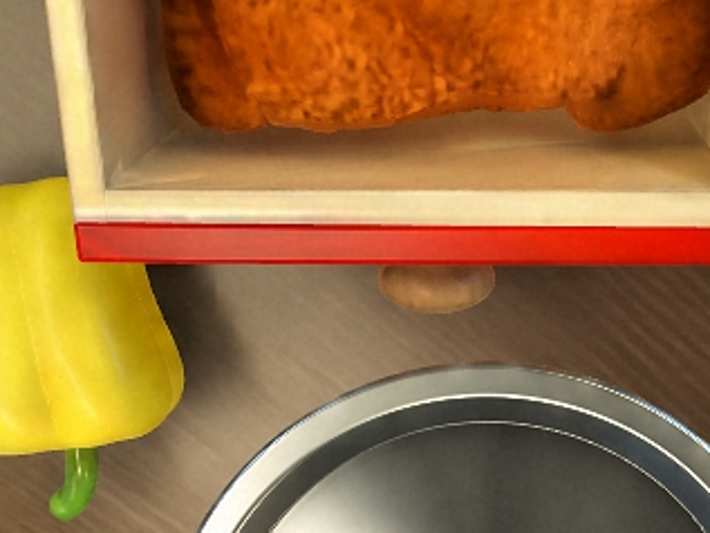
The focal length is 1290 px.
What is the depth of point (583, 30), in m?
0.228
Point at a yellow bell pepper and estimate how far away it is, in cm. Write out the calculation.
Pixel: (86, 350)
Opposite edges: (36, 181), (88, 503)
Span in pixels = √((88 - 36)² + (503 - 181)²) = 326 px
Actual span ≈ 7.2 cm
Depth = focal length × actual span / span in pixels = 1290 × 7.2 / 326 = 28.5 cm
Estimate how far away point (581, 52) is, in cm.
23.0
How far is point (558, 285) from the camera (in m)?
0.304
